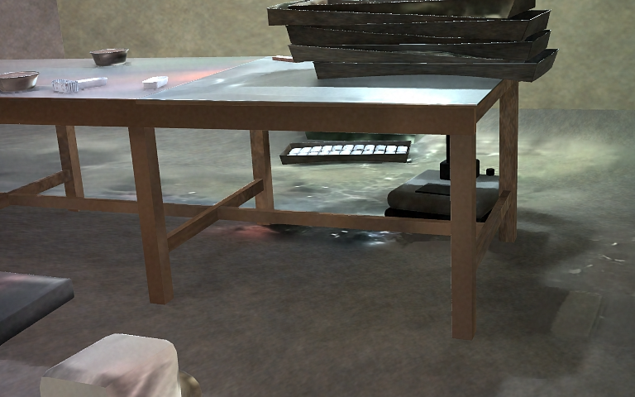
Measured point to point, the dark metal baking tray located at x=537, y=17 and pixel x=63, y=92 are 1.8 m apart.
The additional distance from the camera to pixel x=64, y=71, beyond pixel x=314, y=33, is 0.8 m.
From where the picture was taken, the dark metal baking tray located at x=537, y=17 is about 2.7 m away.
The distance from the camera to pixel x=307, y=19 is 2.9 m.
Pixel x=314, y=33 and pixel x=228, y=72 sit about 0.6 m from each other.
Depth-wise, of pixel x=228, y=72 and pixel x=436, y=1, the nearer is pixel x=436, y=1.
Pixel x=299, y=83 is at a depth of 2.9 m.
